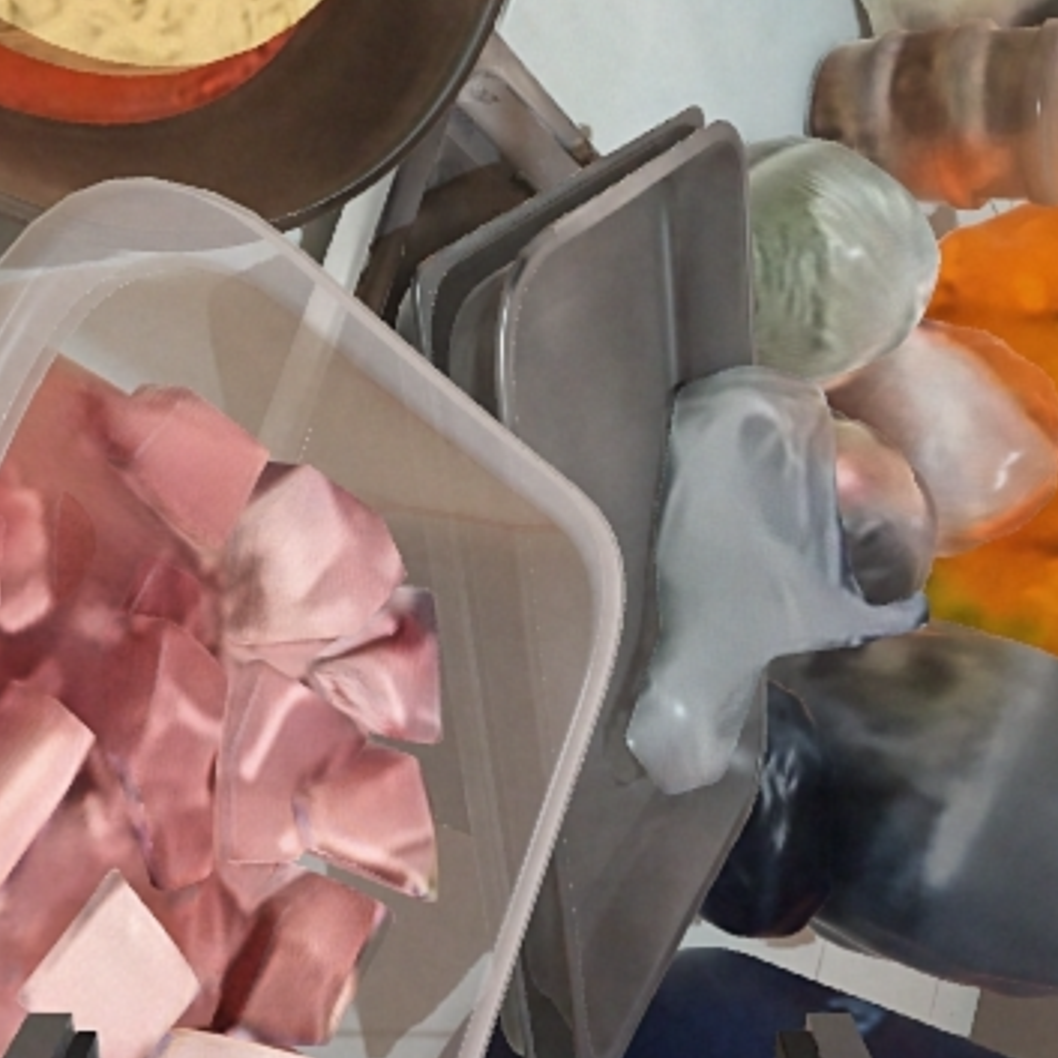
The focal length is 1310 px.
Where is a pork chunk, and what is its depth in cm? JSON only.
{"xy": [157, 454], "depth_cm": 35.3}
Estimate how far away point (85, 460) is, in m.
0.348
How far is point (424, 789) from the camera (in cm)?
42.4
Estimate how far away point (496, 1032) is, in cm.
73.0
